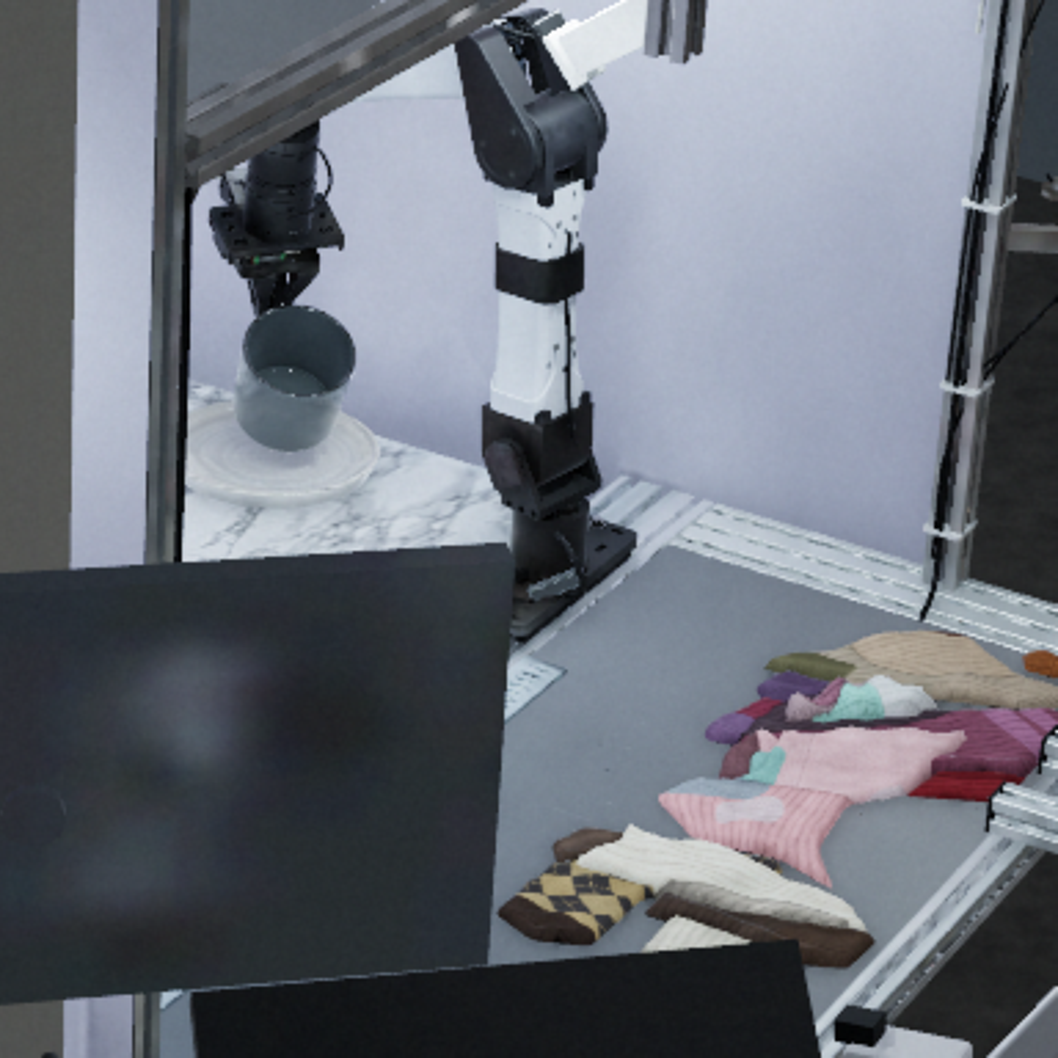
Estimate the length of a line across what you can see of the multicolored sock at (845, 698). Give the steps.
Actual size ≈ 11.0 cm
Endpoints: (788, 702), (925, 694)
Size in the image = sqrt((925 - 788)^2 + (702 - 694)^2) = 137 px
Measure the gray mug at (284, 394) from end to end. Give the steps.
Actual size ≈ 12.4 cm
Endpoints: (267, 447), (314, 307)
Size in the image = sqrt((314 - 267)^2 + (447 - 307)^2) = 148 px
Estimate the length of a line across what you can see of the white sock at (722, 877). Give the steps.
Actual size ≈ 22.1 cm
Endpoints: (557, 841), (851, 906)
Size in the image = sqrt((851 - 557)^2 + (906 - 841)^2) = 301 px
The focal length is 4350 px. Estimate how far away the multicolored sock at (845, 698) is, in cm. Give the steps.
Distance = focal length * actual size / size in the image = 4350 * 11.0 / 137 = 349.3 cm
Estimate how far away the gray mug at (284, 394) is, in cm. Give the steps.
Distance = focal length * actual size / size in the image = 4350 * 12.4 / 148 = 364.5 cm
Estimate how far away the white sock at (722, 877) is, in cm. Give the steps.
Distance = focal length * actual size / size in the image = 4350 * 22.1 / 301 = 319.4 cm
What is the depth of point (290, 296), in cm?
367.8
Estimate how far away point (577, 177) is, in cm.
341.5
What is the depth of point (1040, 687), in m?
3.43
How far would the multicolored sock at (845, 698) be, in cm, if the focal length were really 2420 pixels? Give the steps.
Distance = focal length * actual size / size in the image = 2420 * 11.0 / 137 = 194.3 cm
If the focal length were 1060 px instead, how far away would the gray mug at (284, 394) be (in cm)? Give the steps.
Distance = focal length * actual size / size in the image = 1060 * 12.4 / 148 = 88.8 cm
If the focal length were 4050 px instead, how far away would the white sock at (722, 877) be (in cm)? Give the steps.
Distance = focal length * actual size / size in the image = 4050 * 22.1 / 301 = 297.4 cm
